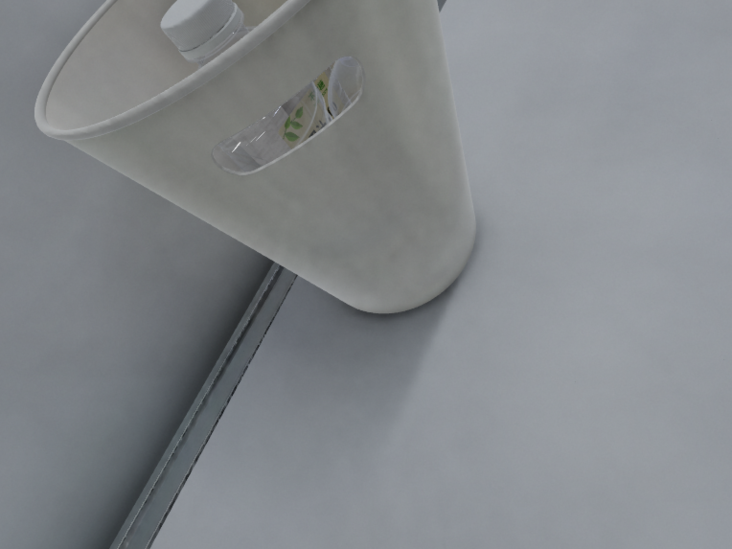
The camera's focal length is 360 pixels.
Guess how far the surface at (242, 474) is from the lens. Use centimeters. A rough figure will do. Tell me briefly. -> The depth is 32 cm.
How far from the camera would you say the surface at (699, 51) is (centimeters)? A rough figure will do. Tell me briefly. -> Around 29 cm.
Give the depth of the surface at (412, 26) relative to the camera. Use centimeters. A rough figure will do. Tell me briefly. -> Depth: 13 cm.
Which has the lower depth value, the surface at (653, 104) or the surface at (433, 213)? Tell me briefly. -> That would be the surface at (433, 213).
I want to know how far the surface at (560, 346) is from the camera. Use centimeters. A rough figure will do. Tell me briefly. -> 26 cm or so.
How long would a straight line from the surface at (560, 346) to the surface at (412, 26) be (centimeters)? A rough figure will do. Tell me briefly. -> The distance is about 23 cm.
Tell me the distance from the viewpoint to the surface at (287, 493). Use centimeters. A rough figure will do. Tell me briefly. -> The depth is 29 cm.
